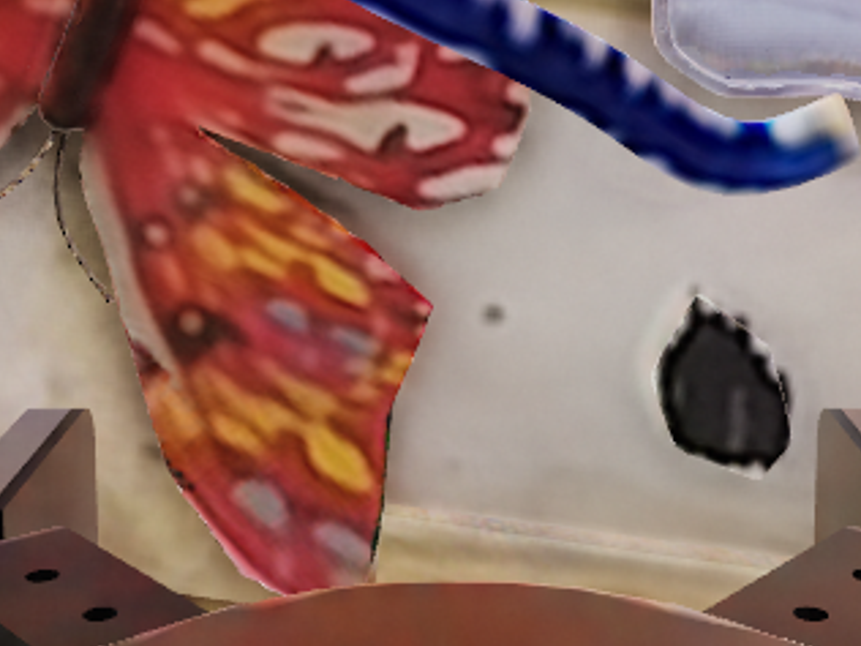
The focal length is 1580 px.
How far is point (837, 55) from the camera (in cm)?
25.3
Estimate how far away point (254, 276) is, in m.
0.26
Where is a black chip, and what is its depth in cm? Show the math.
Pixel: (723, 369)
Endpoints: (662, 349), (787, 447)
Apparent span = √((787 − 662)² + (447 − 349)²) = 159 px
Physical span ≈ 2.6 cm
Depth = focal length × physical span / apparent span = 1580 × 2.6 / 159 = 25.8 cm
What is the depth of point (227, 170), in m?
0.26
